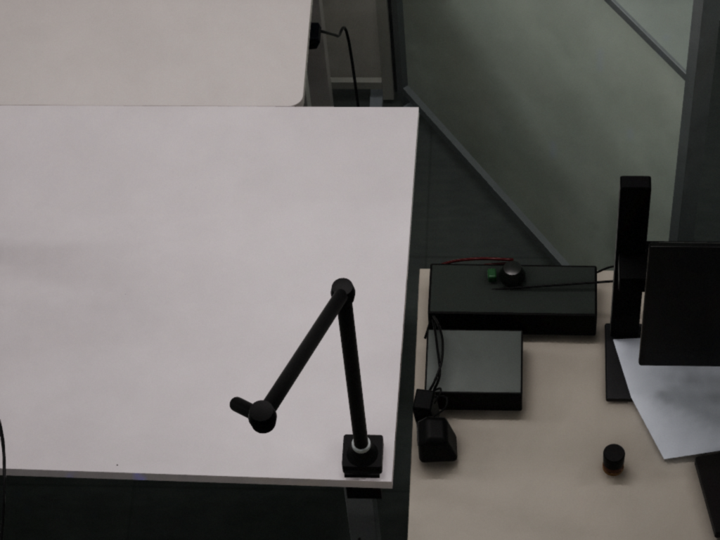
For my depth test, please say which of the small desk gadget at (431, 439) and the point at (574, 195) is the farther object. the point at (574, 195)
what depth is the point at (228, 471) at about 3.71 m
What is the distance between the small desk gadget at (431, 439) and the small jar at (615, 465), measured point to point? about 0.32 m
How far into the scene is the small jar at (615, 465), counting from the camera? about 3.67 m
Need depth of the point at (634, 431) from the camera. about 3.75 m
